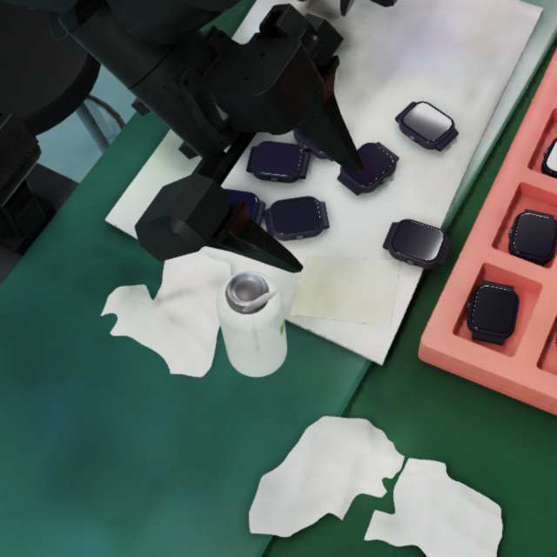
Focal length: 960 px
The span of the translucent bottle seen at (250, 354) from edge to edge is 2in.
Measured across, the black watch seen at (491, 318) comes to 2in.
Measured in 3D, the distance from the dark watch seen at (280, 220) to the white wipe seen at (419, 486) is 11in.
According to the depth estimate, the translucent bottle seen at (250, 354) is 33in from the camera.
